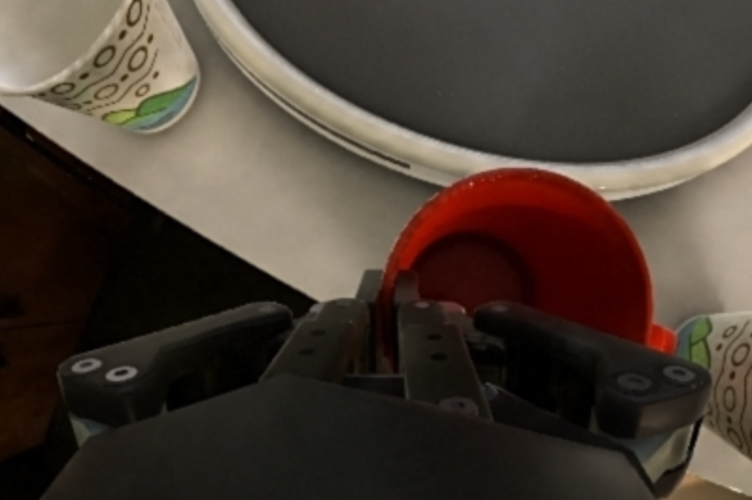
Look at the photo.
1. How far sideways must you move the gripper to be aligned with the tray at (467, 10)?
0.037 meters to the right
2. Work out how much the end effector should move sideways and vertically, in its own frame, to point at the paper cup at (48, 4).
0.170 meters to the left and 0.126 meters up
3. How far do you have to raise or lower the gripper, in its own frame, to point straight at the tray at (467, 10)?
0.119 meters up
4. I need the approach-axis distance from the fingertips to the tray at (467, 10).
About 0.102 meters
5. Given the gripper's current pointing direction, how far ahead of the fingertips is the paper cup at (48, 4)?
About 0.041 meters
